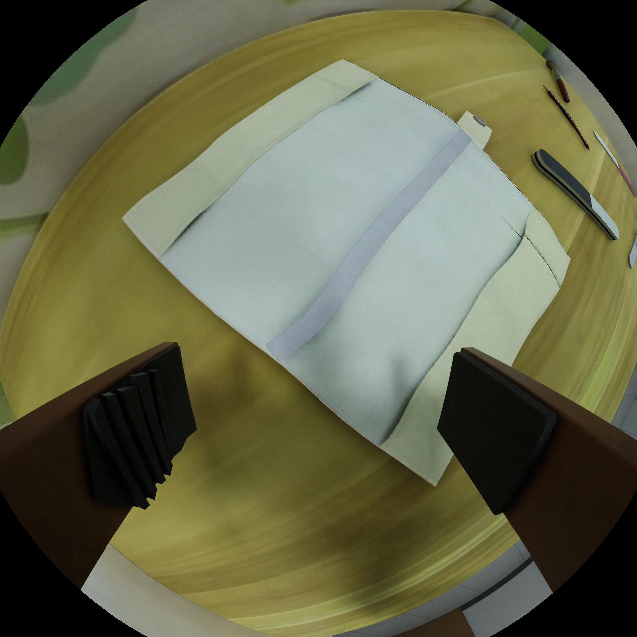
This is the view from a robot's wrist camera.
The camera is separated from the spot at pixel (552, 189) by 13 centimeters.
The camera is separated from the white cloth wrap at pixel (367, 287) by 12 centimeters.
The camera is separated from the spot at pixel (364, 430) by 11 centimeters.
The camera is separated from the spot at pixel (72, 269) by 12 centimeters.
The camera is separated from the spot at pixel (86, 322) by 12 centimeters.
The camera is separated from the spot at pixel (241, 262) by 11 centimeters.
